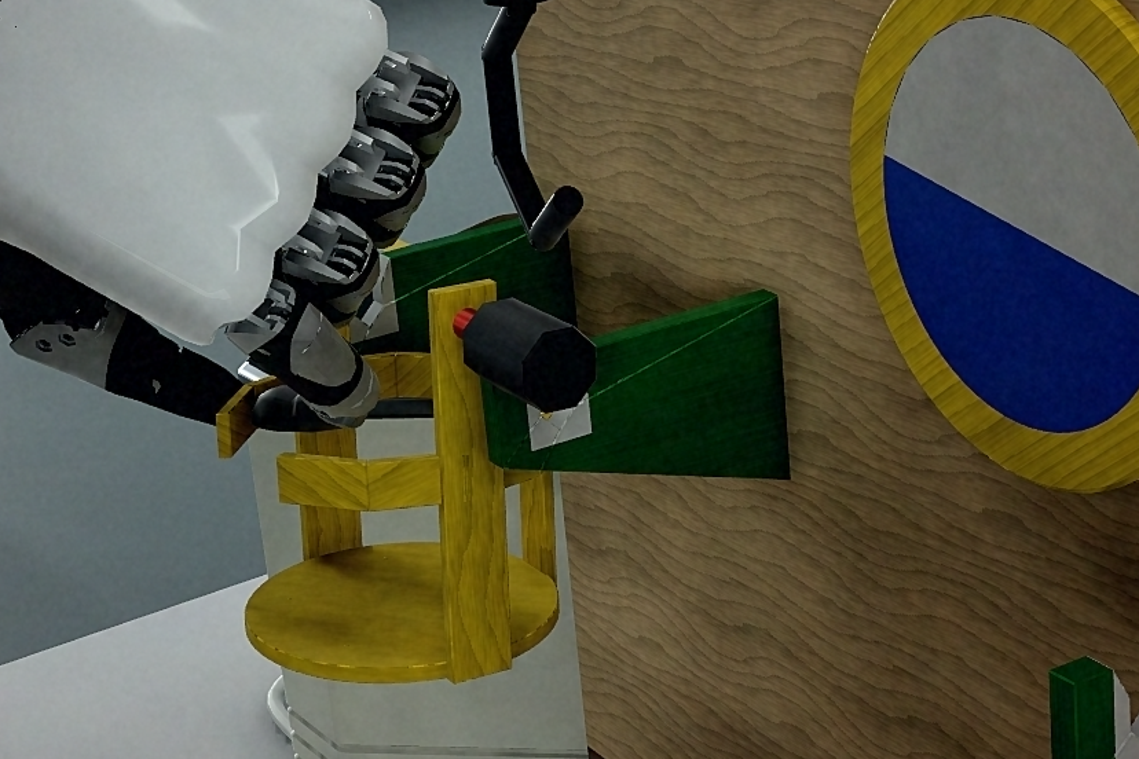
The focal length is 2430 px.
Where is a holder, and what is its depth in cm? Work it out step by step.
Pixel: (468, 601)
Edge pixels: (390, 683), (454, 284)
Span in the image = sqrt((454 - 390)^2 + (683 - 284)^2) = 404 px
Physical span ≈ 9.2 cm
Distance from the camera = focal length * physical span / span in the image = 2430 * 9.2 / 404 = 55.3 cm
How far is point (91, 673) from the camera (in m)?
0.991
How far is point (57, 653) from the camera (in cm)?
101.1
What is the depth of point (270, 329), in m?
0.505
